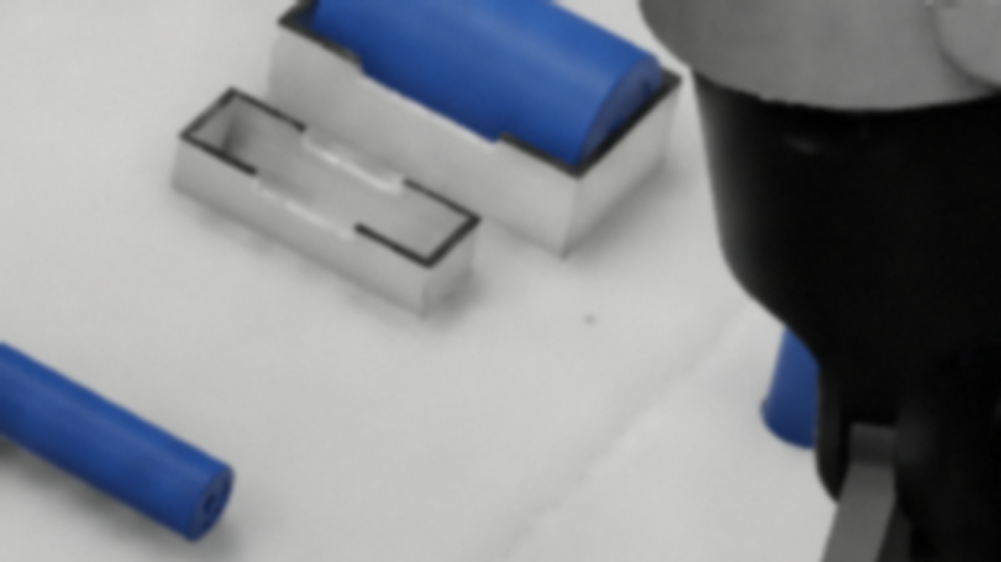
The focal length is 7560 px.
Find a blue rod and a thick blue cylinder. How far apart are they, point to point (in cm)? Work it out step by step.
Blue rod: pixel (179, 502), depth: about 131.1 cm
Thick blue cylinder: pixel (498, 43), depth: about 138.6 cm
Offset in the image plane: about 10.0 cm
Depth offset = 138.6 - 131.1 = 7.5 cm
Total distance = sqrt(offset in the image plane^2 + depth offset^2) = sqrt(10.0^2 + 7.5^2) = 12.5 cm
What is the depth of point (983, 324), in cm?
114.7
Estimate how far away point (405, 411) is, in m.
1.356
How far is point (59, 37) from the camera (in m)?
1.410
